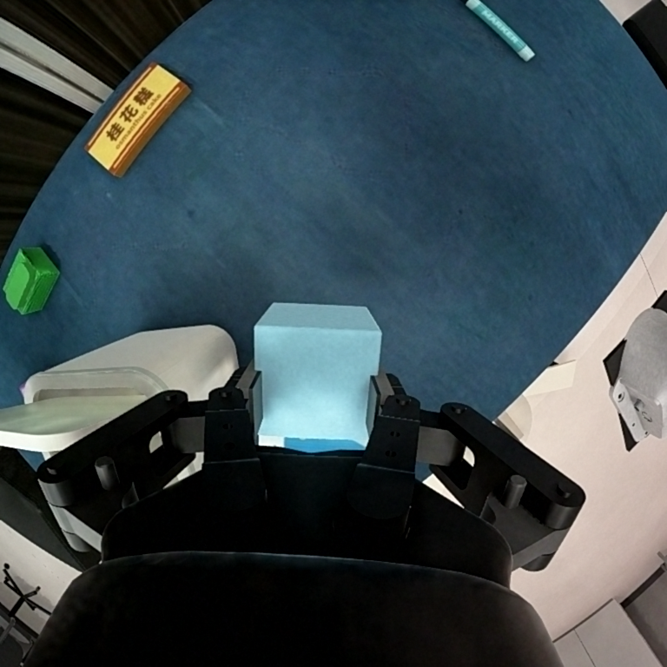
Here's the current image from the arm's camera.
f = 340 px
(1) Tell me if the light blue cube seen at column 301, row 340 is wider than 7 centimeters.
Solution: No.
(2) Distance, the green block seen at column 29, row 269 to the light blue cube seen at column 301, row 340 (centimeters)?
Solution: 36.6 centimeters.
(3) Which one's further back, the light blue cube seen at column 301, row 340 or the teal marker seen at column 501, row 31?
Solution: The teal marker.
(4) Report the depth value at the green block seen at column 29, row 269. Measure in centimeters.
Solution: 27.4 centimeters.
